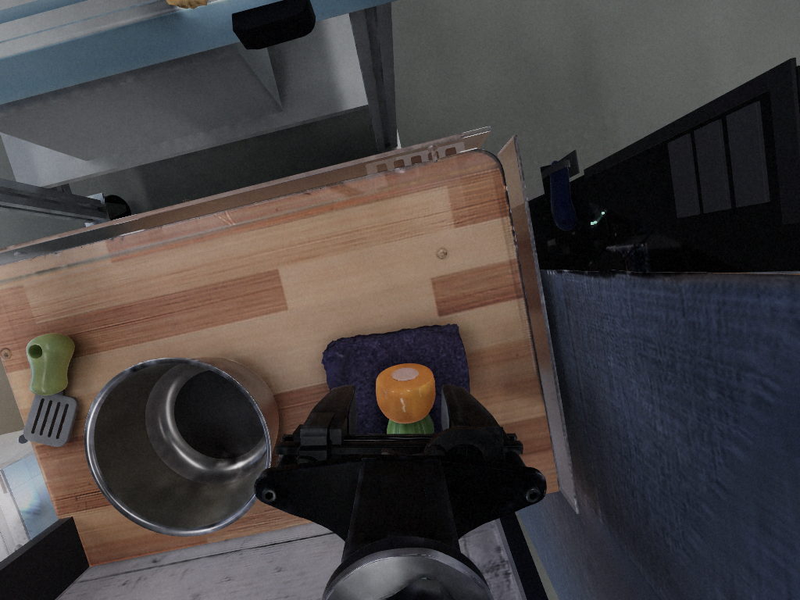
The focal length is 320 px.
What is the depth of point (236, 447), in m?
0.245
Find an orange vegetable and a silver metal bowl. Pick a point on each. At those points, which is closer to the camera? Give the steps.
Orange vegetable: pixel (410, 408), depth: about 18.5 cm
Silver metal bowl: pixel (184, 435), depth: about 24.5 cm
Compare the depths: 18.5 < 24.5
Closer: orange vegetable
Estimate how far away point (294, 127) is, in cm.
72.0
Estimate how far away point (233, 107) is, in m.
0.489
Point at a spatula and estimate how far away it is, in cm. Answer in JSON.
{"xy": [48, 351], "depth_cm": 22.0}
